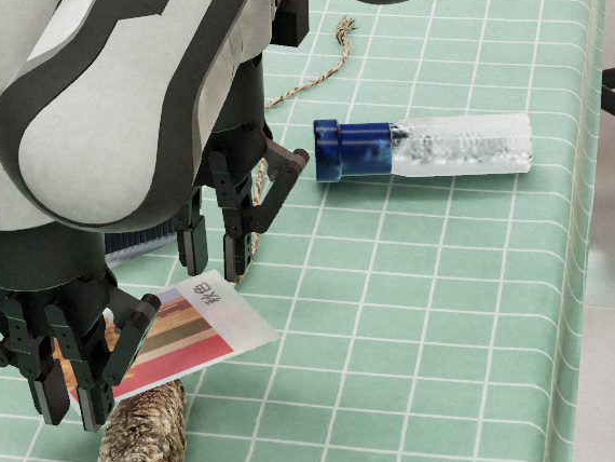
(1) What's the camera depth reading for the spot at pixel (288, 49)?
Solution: 1.69 m
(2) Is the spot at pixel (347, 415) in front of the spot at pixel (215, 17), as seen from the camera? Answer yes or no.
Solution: no
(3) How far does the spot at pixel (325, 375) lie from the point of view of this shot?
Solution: 1.32 m
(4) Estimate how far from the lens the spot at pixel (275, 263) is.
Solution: 1.43 m
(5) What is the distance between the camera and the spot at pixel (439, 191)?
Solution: 1.50 m
